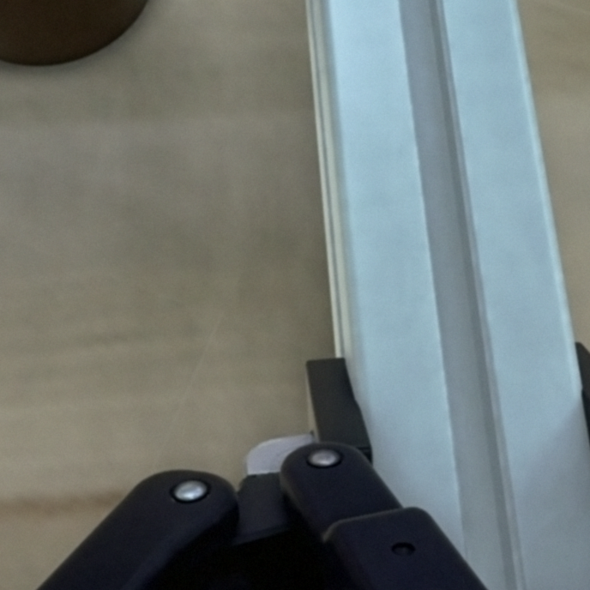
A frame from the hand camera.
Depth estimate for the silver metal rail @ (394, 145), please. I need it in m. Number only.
0.163
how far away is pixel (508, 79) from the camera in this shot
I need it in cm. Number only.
16.8
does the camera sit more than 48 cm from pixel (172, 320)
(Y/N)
N
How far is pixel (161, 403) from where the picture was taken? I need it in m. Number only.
0.215
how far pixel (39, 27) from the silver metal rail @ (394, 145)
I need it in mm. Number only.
116
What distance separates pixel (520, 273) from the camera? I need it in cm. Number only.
15.3
